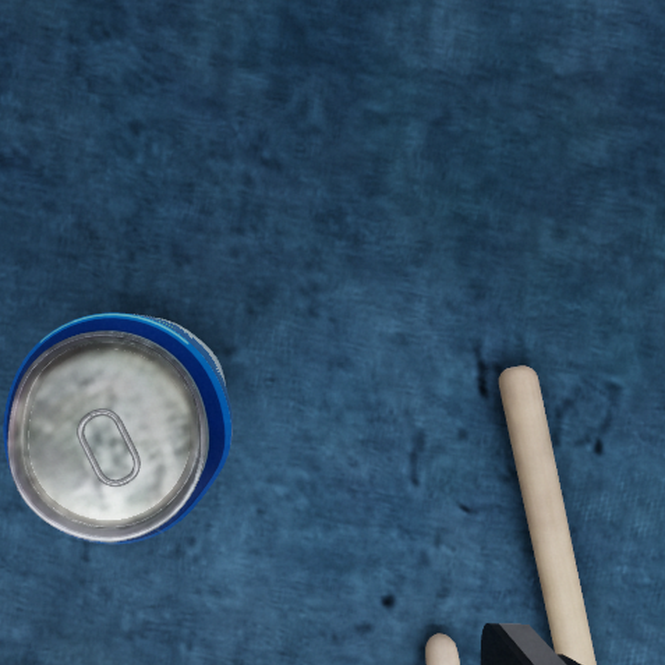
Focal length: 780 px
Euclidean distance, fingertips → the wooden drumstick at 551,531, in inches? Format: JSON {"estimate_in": 8.1}
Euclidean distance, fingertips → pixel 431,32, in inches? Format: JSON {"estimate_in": 10.4}
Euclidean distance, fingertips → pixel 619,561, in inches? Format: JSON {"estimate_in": 9.4}
